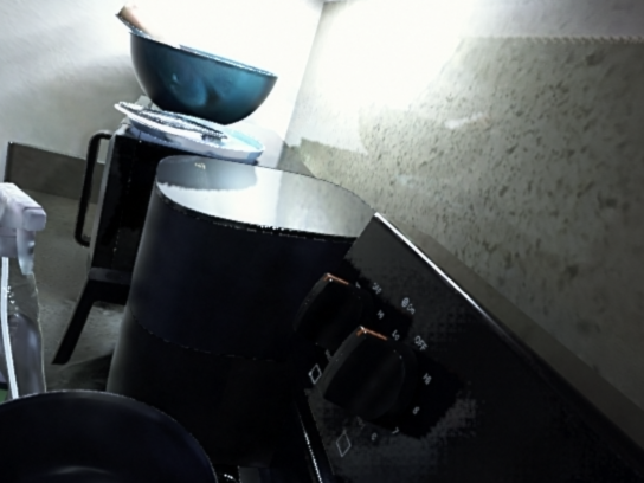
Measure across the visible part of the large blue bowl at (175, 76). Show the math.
True size ≈ 24.8 cm
Edge pixels: (132, 67), (265, 101)
Size in the image = sqrt((265 - 132)^2 + (101 - 67)^2) = 137 px
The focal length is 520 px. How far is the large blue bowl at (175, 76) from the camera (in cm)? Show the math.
Depth = focal length * true size / size in the image = 520 * 24.8 / 137 = 94.1 cm
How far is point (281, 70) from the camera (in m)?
1.22
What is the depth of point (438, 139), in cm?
58.0
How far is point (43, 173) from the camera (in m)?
1.20
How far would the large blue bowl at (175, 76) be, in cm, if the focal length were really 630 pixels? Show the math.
Depth = focal length * true size / size in the image = 630 * 24.8 / 137 = 114.0 cm
